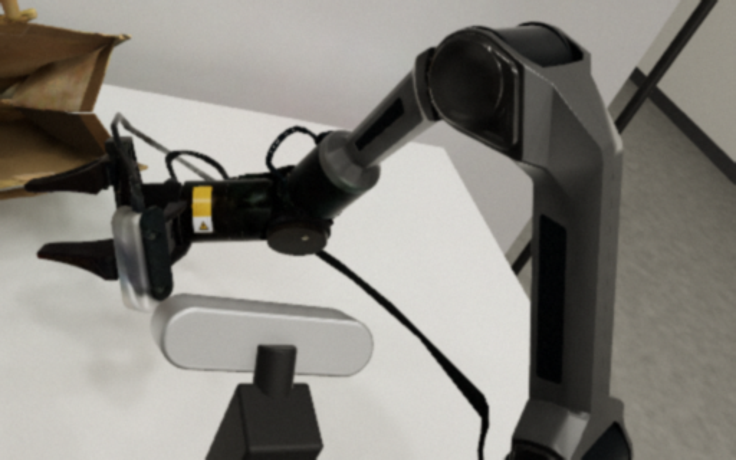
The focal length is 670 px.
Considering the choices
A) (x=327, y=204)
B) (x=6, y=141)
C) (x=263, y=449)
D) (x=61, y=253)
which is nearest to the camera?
(x=263, y=449)

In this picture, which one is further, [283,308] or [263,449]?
[283,308]

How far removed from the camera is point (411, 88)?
0.467 m

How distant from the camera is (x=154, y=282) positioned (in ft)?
1.777

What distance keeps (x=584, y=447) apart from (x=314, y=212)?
0.278 metres

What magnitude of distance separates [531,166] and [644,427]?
6.291ft

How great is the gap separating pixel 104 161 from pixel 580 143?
1.310 feet

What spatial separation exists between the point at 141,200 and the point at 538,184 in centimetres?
30.1

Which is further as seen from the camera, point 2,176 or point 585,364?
point 2,176

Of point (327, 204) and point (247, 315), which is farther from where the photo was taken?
point (327, 204)

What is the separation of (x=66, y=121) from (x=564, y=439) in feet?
1.925

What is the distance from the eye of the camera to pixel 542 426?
45.1cm

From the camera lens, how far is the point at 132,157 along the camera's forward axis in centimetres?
60.3

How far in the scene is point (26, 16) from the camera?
62.7 cm

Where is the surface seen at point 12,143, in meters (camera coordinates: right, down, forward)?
(-0.411, -0.101, 0.778)

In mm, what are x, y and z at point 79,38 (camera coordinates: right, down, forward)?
(-291, -194, 680)

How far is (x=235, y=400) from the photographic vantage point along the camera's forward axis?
258 mm

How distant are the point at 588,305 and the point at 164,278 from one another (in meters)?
0.332

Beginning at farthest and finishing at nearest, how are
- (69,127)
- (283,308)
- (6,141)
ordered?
(6,141) → (69,127) → (283,308)

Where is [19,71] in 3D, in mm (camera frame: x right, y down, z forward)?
(-425, -194, 821)

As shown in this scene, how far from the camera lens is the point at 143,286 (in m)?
0.539

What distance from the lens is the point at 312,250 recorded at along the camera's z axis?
0.618m

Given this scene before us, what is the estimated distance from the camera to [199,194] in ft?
1.930
